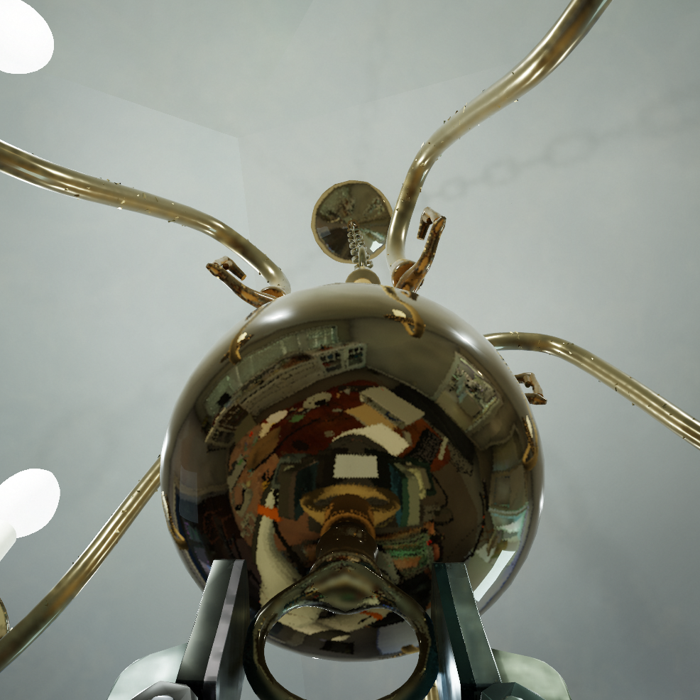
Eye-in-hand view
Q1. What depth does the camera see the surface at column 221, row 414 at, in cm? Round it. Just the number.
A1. 18

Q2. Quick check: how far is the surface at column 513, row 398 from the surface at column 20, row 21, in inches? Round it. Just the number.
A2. 14

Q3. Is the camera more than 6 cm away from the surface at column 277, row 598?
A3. Yes.

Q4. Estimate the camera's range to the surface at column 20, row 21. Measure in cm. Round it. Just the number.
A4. 37

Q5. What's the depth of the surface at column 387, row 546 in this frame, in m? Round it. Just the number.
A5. 0.17

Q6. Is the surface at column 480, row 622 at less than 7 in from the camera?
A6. Yes.

